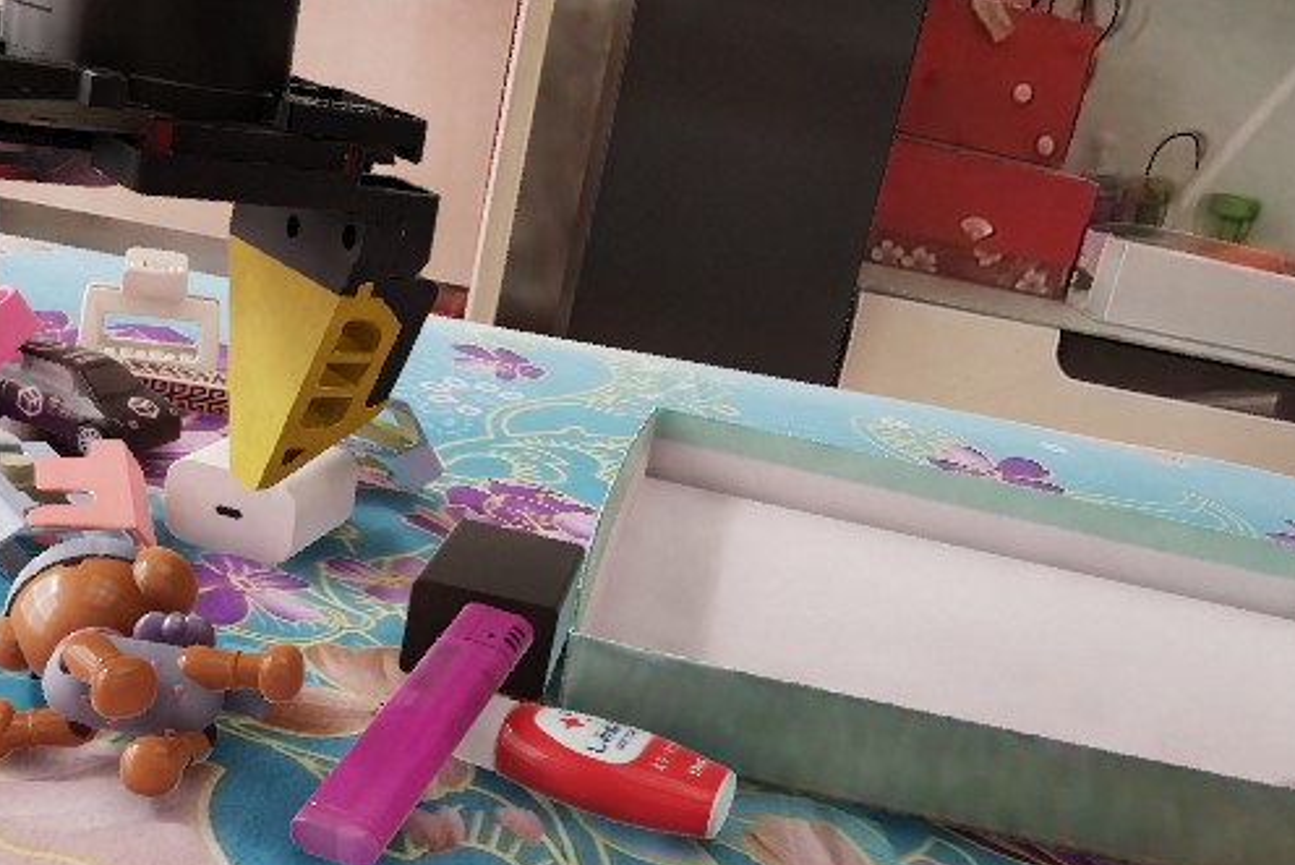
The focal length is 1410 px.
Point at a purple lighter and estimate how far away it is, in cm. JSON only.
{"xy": [442, 714], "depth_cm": 32.3}
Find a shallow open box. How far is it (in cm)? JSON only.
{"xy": [1257, 701], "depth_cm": 49.4}
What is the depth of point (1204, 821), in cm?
36.1
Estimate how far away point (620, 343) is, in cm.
162.7
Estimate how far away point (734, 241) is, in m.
1.612
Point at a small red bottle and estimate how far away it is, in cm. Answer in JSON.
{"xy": [627, 785], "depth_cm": 32.5}
